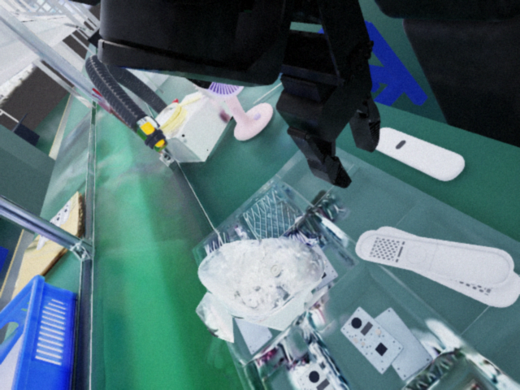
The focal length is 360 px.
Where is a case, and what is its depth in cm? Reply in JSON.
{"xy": [465, 270], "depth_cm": 32.8}
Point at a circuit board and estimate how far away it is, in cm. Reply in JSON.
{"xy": [366, 340], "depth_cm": 37.1}
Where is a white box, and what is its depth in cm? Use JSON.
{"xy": [197, 127], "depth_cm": 86.4}
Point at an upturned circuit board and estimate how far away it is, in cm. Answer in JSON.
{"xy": [405, 366], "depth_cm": 33.5}
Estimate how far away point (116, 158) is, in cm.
153.2
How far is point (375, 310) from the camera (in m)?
0.39
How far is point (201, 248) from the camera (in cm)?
60.7
